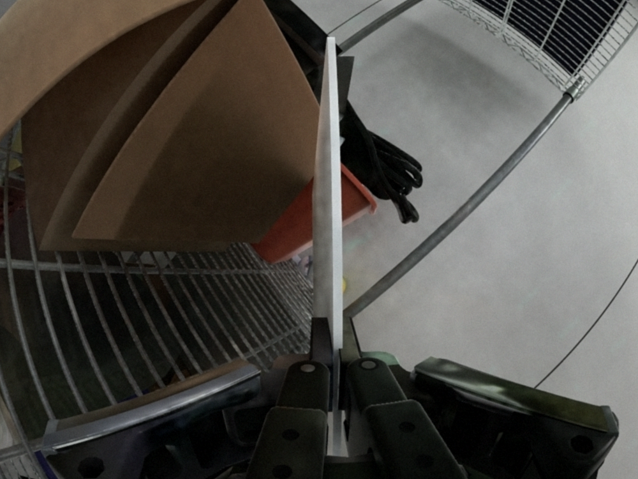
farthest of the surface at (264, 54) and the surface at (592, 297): The surface at (592, 297).
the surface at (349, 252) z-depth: 65.5 centimetres.
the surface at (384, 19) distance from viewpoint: 59.6 centimetres.
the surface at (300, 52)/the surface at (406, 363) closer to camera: The surface at (300, 52).
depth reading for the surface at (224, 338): 67.9 centimetres.
